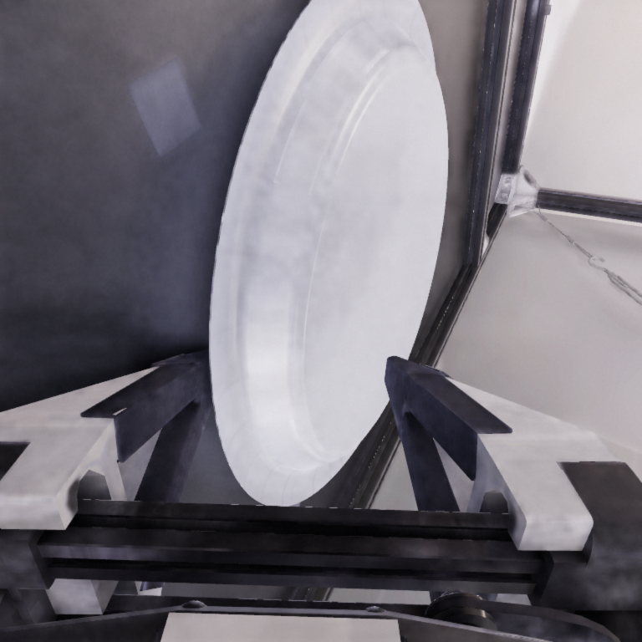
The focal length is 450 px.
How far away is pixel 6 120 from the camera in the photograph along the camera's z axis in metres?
0.089

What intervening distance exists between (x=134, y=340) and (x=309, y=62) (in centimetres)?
10.7

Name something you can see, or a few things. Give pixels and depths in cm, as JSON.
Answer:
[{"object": "white plate", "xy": [374, 94], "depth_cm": 16.6}]

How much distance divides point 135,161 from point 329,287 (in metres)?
0.080

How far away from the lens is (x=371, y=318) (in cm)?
22.5

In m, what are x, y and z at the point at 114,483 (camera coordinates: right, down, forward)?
(-0.042, 0.033, 0.091)

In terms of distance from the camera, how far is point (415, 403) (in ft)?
0.425

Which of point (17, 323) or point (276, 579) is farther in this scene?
point (17, 323)

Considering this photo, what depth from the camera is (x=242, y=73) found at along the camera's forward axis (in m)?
0.142

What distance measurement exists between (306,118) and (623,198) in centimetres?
57.2

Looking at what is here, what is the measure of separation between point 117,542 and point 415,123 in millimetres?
205

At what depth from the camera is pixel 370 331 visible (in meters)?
0.229

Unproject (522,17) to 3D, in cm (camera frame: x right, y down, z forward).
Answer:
(21.3, -32.0, 47.7)

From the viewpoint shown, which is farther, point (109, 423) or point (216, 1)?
point (216, 1)

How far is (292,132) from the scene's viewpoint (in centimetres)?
14.7

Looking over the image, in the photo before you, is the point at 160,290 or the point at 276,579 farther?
the point at 160,290

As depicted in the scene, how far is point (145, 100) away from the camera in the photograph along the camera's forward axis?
115 mm

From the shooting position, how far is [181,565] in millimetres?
81
